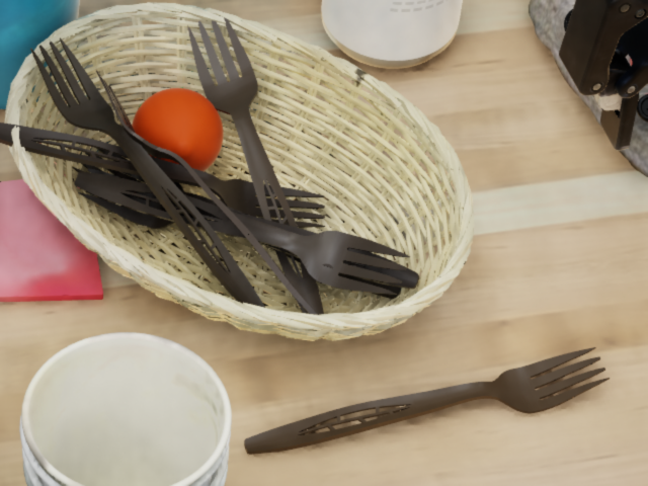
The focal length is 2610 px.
The distance separating the black fork at 515,388 and the spot at 332,460 is roughly 0.3 feet.
The camera is separated from the black fork at 515,388 by 3.8 feet.
Seen from the camera, the spot at 304,214 lies at a depth of 4.0 feet.
Looking through the camera, the dark fork at 95,110 is about 4.0 feet away.
In the real scene, the dark fork at 95,110 and the spot at 55,284 are separated by 0.3 feet, point to point.
The actual distance between the spot at 245,355 and the spot at 145,57 is close to 0.5 feet.
Along the camera's viewing axis, the spot at 360,226 is 4.0 feet out.
